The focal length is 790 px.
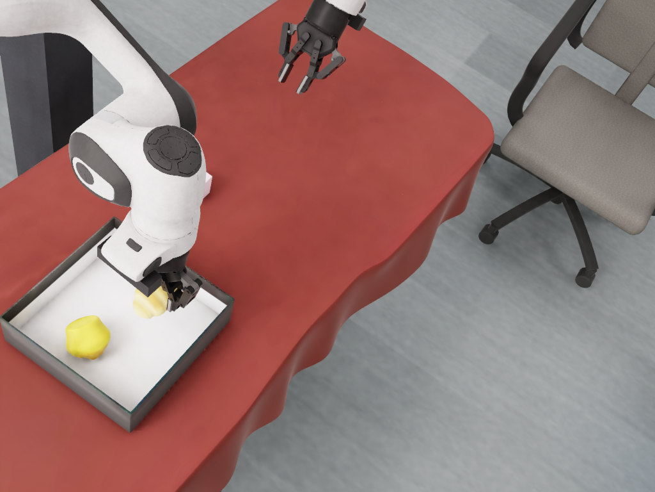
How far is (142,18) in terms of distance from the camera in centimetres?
277.3

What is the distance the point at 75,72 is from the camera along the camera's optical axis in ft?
5.90

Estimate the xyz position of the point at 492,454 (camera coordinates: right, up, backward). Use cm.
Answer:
(45.1, -56.8, -214.5)

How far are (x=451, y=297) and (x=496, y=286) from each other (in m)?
0.16

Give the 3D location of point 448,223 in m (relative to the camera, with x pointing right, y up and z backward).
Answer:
(0.394, 0.074, -2.570)

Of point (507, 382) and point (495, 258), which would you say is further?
point (495, 258)

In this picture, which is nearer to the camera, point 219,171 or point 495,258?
point 219,171

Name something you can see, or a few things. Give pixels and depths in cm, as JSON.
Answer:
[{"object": "yellow rounded block", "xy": [91, 342], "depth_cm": 119.4}]

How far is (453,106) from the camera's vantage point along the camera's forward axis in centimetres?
176.2

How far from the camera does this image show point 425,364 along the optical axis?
2255 mm

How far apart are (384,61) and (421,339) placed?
0.87 metres

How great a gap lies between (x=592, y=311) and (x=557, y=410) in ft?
1.31

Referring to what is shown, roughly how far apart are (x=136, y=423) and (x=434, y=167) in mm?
810

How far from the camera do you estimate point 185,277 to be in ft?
3.63

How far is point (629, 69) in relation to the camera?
8.112ft

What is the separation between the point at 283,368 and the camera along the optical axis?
1323 mm

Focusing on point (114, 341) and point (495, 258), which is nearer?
point (114, 341)

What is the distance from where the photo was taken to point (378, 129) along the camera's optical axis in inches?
65.65
